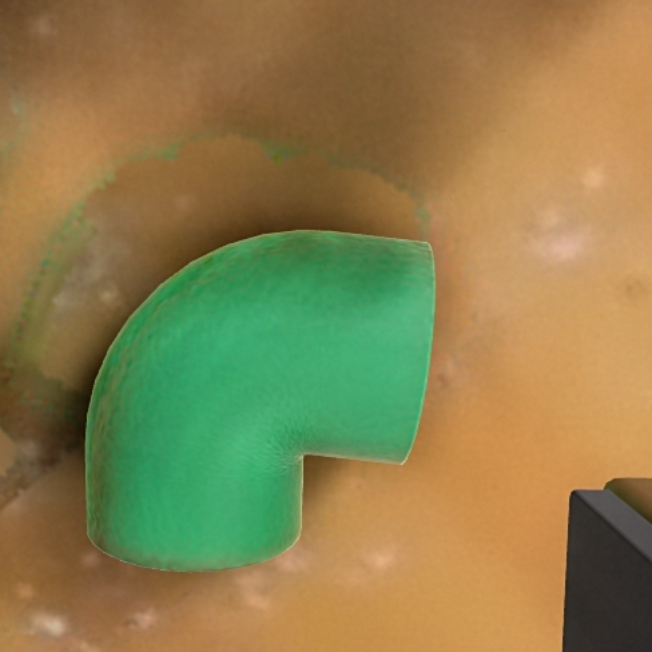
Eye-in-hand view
[request] Of the green elbow near 298,373 and the spot at pixel 643,116, which lies nearer to the camera? Reply in plain English.
[reply] I'd say the green elbow near 298,373.
[request] Depth reading at the spot at pixel 283,377? Measure in millimetres. Reply in plain English.
[reply] 151 mm or so.
[request] Need depth of the spot at pixel 110,466 from the camera. Measure in millimetres. Reply in plain English.
[reply] About 157 mm.
